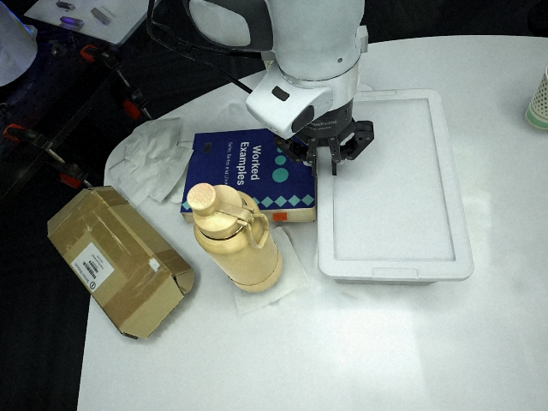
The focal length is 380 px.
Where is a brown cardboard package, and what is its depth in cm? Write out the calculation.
Pixel: (89, 221)
Edges: (87, 289), (151, 227)
Size in the image = √((151 - 87)² + (289 - 227)²) = 89 px
Actual size ≈ 14.6 cm
Depth = focal length · actual size / size in the image = 380 · 14.6 / 89 = 62.3 cm
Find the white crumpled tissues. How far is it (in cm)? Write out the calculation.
Pixel: (148, 137)
Edges: (137, 182), (180, 118)
Size in the image = √((180 - 137)² + (182 - 118)²) = 77 px
Actual size ≈ 17.5 cm
Depth = focal length · actual size / size in the image = 380 · 17.5 / 77 = 86.4 cm
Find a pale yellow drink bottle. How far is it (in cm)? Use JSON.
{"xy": [238, 255], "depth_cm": 47.5}
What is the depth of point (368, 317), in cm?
59.6
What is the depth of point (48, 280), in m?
1.522
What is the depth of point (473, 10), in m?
1.863
